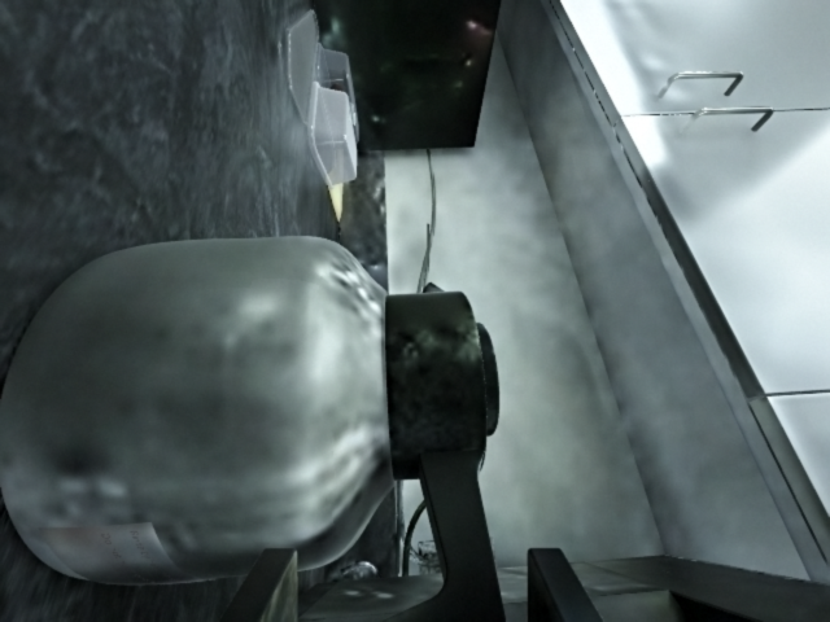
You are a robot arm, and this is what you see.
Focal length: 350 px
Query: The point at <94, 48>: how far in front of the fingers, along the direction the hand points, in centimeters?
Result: Something like 7.5 cm.
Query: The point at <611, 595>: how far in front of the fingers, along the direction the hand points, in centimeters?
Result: Something like 20.8 cm.
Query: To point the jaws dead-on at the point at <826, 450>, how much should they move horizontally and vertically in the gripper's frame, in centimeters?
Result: The alignment correction needed for the point at <826, 450> in the tool frame is 34.6 cm to the right and 5.1 cm down.
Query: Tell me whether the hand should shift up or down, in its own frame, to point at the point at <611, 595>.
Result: In the tool frame, the vertical direction toward the point at <611, 595> is down.
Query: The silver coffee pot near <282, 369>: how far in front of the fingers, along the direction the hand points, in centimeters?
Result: Something like 3.5 cm.
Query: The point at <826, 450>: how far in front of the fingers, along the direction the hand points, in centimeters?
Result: Something like 21.4 cm.
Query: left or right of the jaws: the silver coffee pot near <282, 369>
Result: Easy: left.
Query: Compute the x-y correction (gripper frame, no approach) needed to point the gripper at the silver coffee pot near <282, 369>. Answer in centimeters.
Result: You'd move 4.3 cm to the left and 4.4 cm up.
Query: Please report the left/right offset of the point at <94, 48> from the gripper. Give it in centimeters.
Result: Estimate: 14.4 cm to the left.
